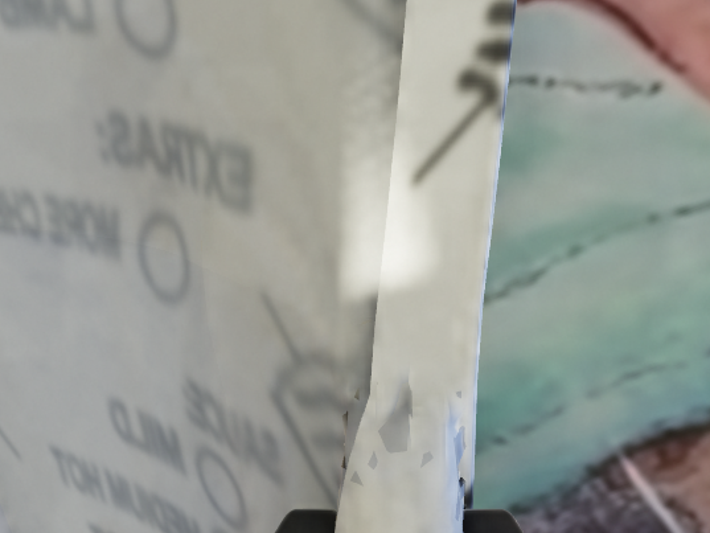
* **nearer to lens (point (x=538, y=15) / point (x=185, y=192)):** point (x=185, y=192)
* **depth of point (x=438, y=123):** 10.7cm
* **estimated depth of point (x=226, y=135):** 11.9cm
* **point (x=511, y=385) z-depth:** 19.5cm
